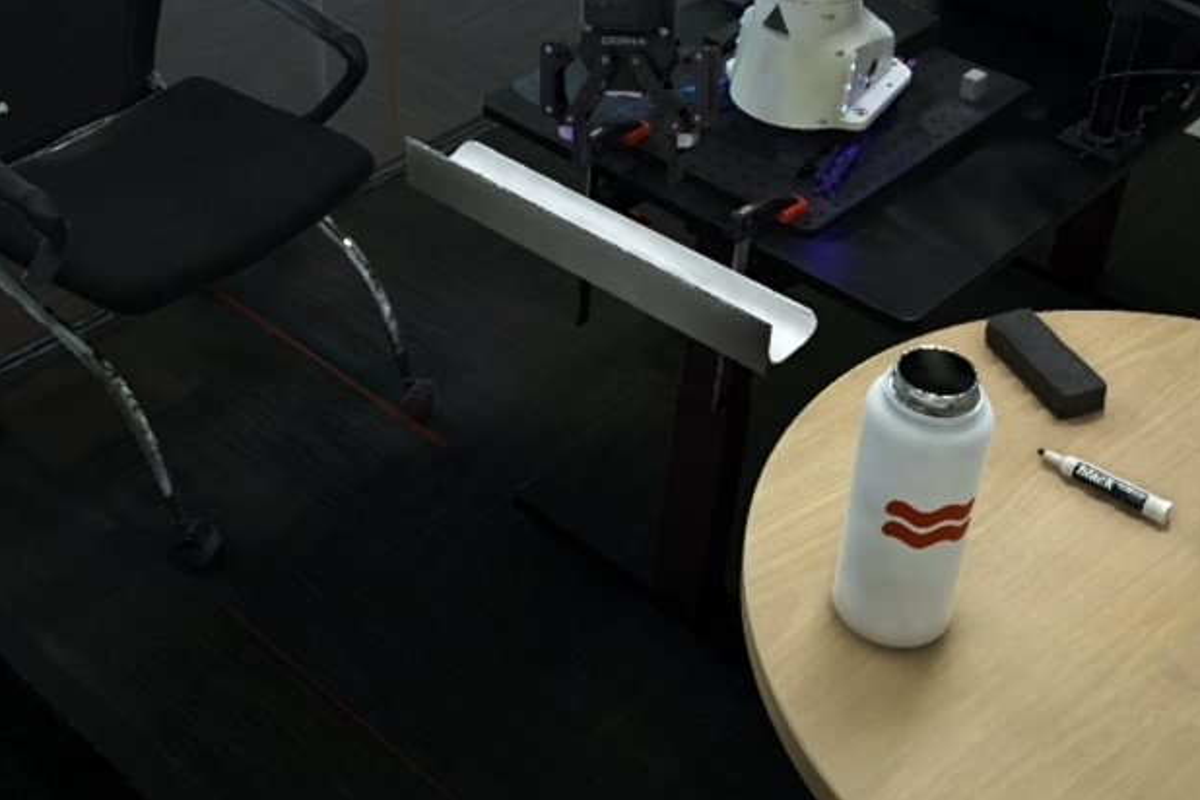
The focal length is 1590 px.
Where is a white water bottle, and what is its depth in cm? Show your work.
Position in the image: (925, 472)
Endpoints: (850, 483), (974, 508)
Size in pixels = √((974 − 850)² + (508 − 483)²) = 126 px
Real size ≈ 8.8 cm
Distance = focal length × real size / size in pixels = 1590 × 8.8 / 126 = 111.0 cm
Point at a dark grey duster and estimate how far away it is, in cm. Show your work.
Position in the image: (1080, 391)
Endpoints: (996, 316), (1093, 413)
Size in pixels = √((1093 − 996)² + (413 − 316)²) = 137 px
Real size ≈ 13.0 cm
Distance = focal length × real size / size in pixels = 1590 × 13.0 / 137 = 150.9 cm
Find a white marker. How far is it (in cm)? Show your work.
Position in the image: (1121, 488)
Endpoints: (1039, 449), (1168, 514)
Size in pixels = √((1168 − 1039)² + (514 − 449)²) = 144 px
Real size ≈ 11.7 cm
Distance = focal length × real size / size in pixels = 1590 × 11.7 / 144 = 129.2 cm
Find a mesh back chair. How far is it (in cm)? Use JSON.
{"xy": [129, 173], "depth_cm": 222.4}
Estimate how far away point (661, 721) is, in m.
1.973
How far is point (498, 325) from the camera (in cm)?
264.0
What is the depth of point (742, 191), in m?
1.677
